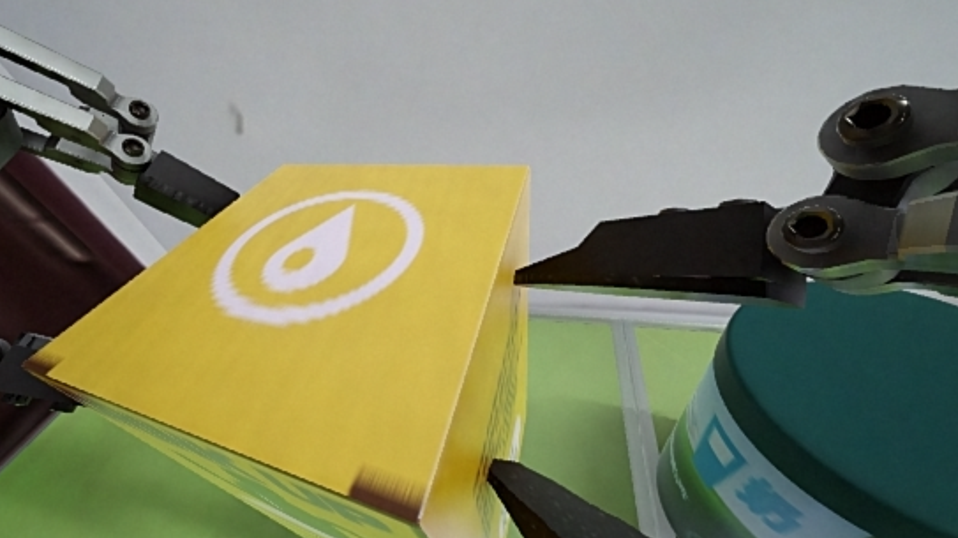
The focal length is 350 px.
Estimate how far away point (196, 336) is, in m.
0.075
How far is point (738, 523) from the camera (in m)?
0.163
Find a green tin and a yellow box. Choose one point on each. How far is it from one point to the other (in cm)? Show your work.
Green tin: pixel (741, 491), depth ≈ 15.3 cm
Yellow box: pixel (339, 300), depth ≈ 7.6 cm
Offset in the image plane ≈ 17.9 cm
Depth offset = 15.3 − 7.6 = 7.7 cm
Straight-line distance = √(offset in the image plane² + depth offset²) = √(17.9² + 7.7²) = 19.5 cm
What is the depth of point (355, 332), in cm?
6.8
